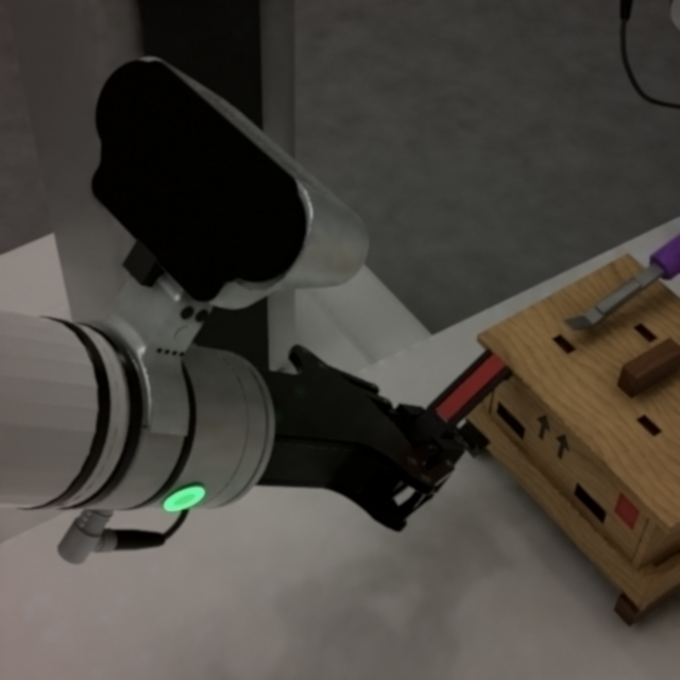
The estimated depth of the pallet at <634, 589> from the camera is 21.9 inches.
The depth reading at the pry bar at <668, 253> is 22.6 inches.
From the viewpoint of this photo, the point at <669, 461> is 21.0 inches away.
